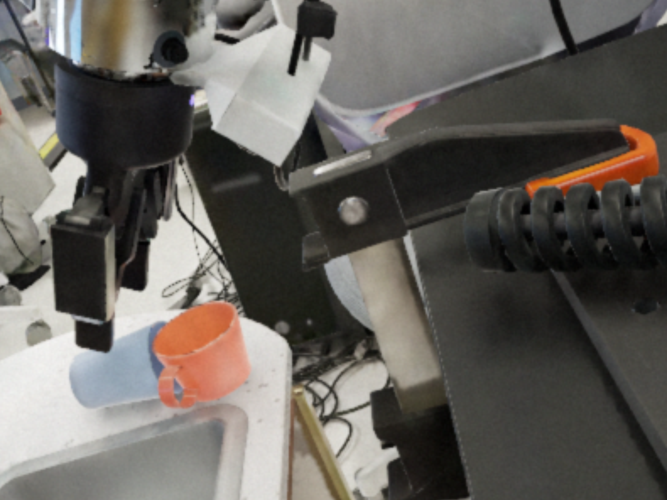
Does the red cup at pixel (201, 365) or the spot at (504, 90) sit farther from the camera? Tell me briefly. The red cup at pixel (201, 365) is the more distant one.
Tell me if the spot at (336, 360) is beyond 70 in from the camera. Nope
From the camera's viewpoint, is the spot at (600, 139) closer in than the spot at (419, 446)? Yep
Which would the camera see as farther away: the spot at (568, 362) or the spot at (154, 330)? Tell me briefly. The spot at (154, 330), by depth.
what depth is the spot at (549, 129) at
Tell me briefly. Somewhere near 9.7 in.
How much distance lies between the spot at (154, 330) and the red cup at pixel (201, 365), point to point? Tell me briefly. They're about 2.5 in apart.
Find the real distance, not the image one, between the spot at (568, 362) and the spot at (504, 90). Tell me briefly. The distance is about 8.3 in.
